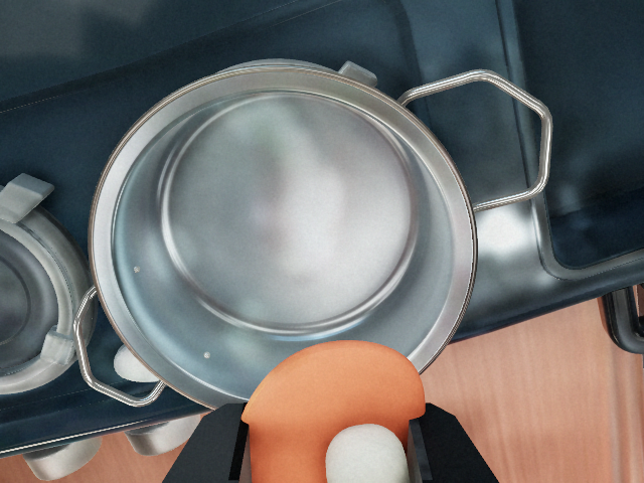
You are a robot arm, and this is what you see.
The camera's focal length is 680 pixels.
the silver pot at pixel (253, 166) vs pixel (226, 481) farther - The silver pot at pixel (253, 166).
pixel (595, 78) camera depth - 228 mm.
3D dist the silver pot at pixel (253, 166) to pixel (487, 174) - 71 mm.
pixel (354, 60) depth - 198 mm.
